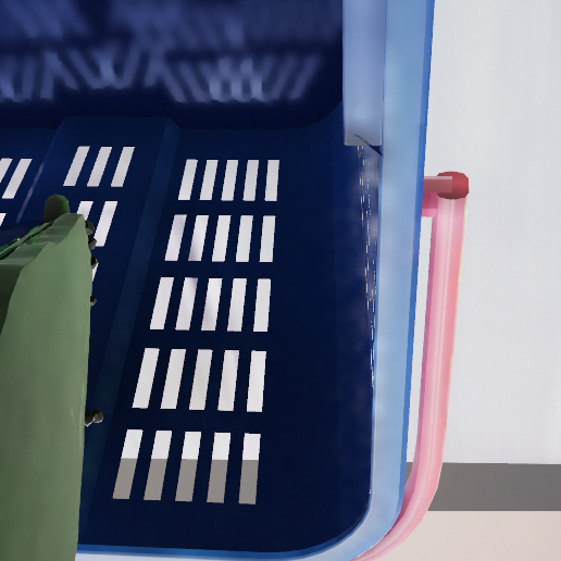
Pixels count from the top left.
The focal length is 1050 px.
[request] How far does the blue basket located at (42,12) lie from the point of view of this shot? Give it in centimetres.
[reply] 29.4 cm.
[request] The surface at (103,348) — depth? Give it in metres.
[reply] 0.242 m.
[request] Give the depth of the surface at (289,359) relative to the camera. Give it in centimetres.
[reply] 24.0 cm.
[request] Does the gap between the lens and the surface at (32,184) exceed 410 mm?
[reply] No.
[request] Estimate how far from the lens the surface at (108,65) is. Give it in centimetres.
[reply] 30.2 cm.
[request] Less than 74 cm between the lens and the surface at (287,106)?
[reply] Yes.
